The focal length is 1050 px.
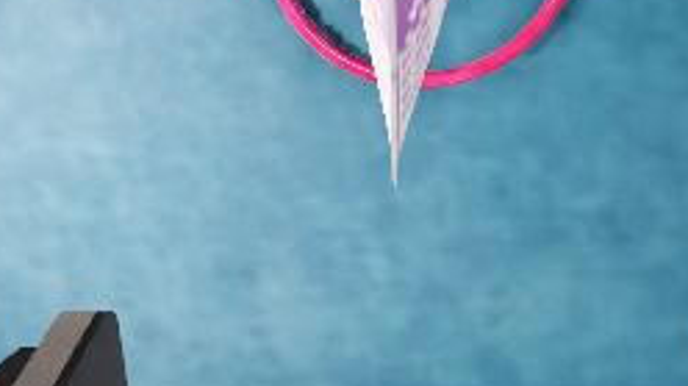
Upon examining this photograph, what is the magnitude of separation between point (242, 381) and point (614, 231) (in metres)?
0.18

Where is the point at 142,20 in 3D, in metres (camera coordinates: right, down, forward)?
(-0.077, -0.066, 0.411)

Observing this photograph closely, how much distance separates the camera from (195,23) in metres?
0.41

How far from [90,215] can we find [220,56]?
9.2 cm

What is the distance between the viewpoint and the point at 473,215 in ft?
1.43

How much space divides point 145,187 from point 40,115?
0.05m

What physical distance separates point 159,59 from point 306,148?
0.220ft

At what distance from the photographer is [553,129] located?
416 mm

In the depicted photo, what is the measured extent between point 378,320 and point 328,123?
0.312 ft

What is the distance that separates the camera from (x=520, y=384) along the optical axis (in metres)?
0.47

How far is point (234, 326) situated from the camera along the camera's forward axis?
47.1 centimetres

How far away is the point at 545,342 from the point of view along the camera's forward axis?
46.2cm

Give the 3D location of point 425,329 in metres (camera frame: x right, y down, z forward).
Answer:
(0.036, 0.060, 0.464)

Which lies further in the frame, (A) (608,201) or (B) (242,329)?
(B) (242,329)

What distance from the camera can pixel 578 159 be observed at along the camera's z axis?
421 millimetres

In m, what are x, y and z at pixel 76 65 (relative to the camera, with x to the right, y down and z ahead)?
(-0.104, -0.050, 0.422)

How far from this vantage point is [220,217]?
44.7 cm

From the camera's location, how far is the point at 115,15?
1.348ft

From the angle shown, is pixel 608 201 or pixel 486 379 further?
pixel 486 379

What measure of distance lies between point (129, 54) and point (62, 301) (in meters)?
0.12
